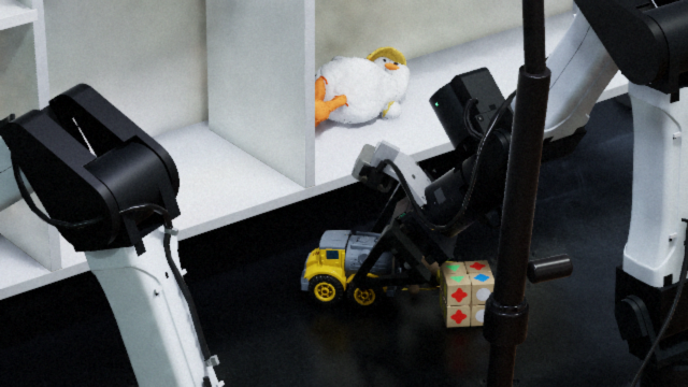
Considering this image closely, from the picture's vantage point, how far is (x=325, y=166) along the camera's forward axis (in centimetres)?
262.4

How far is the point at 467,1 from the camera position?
9.518 feet

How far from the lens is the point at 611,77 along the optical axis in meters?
2.303

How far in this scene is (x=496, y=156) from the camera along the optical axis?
237.9cm

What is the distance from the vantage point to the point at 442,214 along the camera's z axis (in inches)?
97.01

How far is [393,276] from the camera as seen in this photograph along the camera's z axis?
2476 mm

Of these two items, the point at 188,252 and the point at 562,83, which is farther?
the point at 188,252

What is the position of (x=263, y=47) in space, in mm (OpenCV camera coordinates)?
(-83, -152, 2568)

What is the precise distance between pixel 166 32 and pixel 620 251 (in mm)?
542

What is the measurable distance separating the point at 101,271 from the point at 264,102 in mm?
653

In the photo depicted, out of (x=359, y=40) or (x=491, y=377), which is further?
(x=359, y=40)

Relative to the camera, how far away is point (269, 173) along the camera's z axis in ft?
8.555

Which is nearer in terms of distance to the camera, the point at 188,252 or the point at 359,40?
the point at 188,252

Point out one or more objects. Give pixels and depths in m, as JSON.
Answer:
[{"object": "white plush duck", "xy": [341, 90], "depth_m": 2.689}]

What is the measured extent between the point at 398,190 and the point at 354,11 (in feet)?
1.077

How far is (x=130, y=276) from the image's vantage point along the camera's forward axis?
77.15 inches

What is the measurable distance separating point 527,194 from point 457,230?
16.04 inches

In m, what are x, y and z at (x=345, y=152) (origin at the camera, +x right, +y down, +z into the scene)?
(0.002, -0.045, 2.655)
